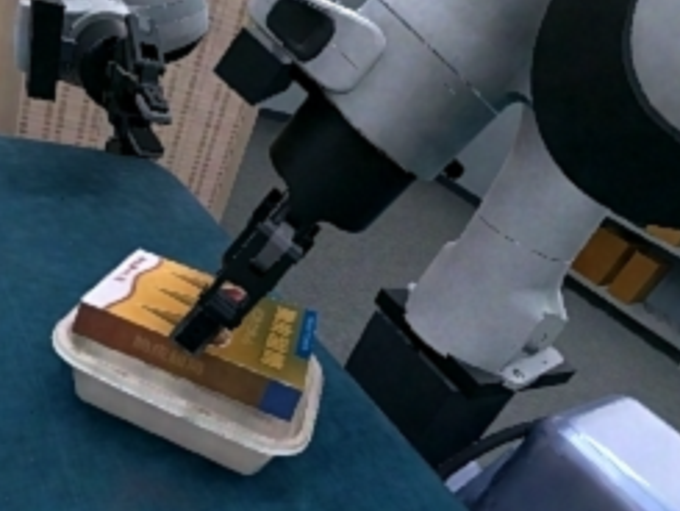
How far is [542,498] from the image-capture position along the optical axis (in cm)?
56.0

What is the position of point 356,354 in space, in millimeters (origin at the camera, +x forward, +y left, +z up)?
(692, -13, -128)

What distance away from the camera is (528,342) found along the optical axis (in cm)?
62.4

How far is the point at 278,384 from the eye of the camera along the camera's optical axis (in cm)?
32.5

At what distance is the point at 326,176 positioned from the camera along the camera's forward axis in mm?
283

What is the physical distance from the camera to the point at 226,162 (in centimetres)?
123.8

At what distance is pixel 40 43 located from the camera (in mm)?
485

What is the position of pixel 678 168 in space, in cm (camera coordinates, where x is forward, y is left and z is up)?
(16.4, -9.0, 2.3)

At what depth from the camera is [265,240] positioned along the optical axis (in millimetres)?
265

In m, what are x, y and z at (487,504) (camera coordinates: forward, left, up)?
(0.604, -0.153, -0.275)

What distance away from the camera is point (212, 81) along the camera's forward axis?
1129 millimetres

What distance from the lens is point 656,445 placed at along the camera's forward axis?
23.60 inches
